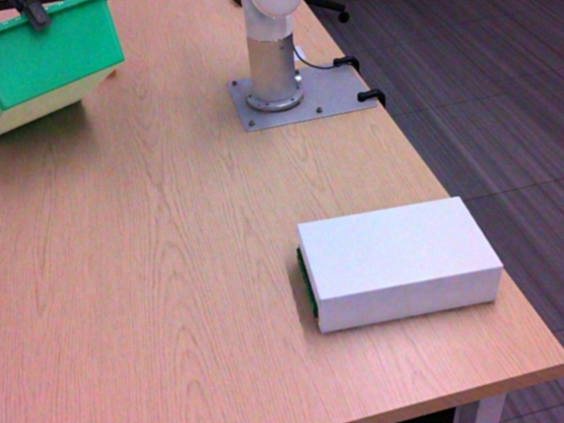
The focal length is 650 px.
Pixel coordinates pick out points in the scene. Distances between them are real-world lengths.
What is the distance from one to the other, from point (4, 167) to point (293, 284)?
2.221 ft

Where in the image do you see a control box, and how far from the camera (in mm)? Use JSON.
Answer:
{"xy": [373, 262], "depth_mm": 919}

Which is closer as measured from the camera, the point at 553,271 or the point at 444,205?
the point at 444,205

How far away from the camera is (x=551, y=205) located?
221.5 centimetres

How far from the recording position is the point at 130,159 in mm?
1290

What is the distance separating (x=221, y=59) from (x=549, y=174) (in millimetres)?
1363

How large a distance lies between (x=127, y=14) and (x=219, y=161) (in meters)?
0.809

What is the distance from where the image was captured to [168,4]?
1881mm

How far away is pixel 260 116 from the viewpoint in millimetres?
1372

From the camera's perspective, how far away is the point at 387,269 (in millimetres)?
907

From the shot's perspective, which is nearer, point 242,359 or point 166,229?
point 242,359

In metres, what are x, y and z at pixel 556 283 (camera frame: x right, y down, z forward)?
(0.822, 0.217, 1.943)

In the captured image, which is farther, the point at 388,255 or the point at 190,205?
the point at 190,205

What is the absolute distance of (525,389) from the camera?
1676mm

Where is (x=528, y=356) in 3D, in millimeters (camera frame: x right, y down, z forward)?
(331, 195, 872)

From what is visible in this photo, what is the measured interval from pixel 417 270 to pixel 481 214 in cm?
139.4

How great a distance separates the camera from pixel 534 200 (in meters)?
2.239

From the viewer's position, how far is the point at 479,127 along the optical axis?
2.603 m
